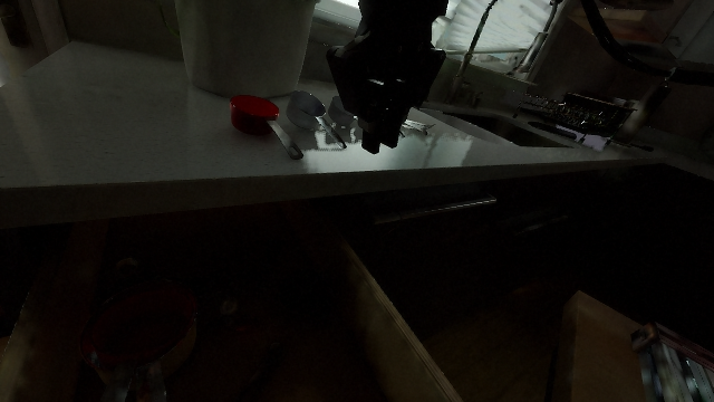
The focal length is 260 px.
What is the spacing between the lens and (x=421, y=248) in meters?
0.599

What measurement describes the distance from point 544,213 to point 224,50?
1068 mm

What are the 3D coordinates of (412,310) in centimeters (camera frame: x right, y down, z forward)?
(16.7, 33.3, 80.2)

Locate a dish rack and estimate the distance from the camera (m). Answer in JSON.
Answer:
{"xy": [606, 118], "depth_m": 1.292}

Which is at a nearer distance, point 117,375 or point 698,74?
point 117,375

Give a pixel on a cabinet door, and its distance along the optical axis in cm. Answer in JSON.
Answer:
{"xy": [518, 256], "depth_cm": 108.7}

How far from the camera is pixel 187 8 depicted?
16.46 inches

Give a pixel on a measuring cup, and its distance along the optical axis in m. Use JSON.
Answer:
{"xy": [143, 384], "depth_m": 0.201}

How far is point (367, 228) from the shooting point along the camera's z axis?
45.4 centimetres

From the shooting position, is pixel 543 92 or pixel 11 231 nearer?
pixel 11 231

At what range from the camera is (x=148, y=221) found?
0.398 m

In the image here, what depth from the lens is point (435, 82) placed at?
1143mm

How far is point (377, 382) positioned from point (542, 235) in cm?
110.9

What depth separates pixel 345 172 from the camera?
33.9 cm

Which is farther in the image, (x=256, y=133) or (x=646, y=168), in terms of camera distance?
(x=646, y=168)

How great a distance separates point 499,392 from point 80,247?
4.532ft

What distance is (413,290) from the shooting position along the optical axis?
717 millimetres

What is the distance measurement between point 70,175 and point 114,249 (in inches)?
7.01

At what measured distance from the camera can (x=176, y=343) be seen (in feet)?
0.779

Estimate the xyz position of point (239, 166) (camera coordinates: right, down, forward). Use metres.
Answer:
(-0.128, -0.037, 0.287)
